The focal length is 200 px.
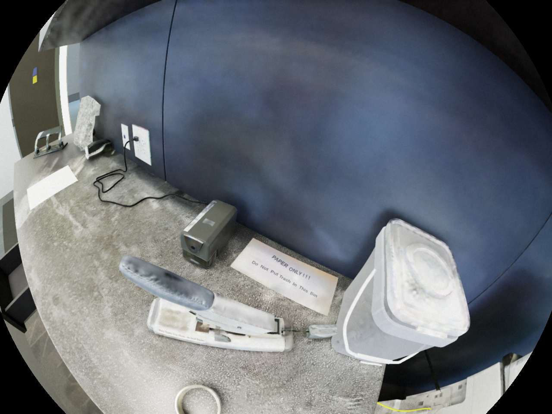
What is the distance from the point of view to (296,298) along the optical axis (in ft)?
1.50

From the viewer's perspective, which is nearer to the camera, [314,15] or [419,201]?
[314,15]

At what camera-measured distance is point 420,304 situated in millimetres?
215

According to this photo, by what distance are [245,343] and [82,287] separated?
1.374ft

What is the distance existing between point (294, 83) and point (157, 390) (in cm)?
64.9

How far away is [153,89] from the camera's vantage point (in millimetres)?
499

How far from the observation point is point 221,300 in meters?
0.27

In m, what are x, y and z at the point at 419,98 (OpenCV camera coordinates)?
(0.254, -0.192, 0.261)

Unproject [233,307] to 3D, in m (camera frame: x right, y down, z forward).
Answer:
(-0.064, 0.152, 0.277)

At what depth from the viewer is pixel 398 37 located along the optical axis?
0.22m

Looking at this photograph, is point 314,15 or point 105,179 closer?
point 314,15

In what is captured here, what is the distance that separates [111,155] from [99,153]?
73mm

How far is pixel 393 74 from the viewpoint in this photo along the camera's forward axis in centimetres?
26.2

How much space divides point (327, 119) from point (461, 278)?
55.1 centimetres

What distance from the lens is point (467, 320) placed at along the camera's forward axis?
0.19m

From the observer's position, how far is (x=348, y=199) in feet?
1.39

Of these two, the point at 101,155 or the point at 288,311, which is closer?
the point at 288,311
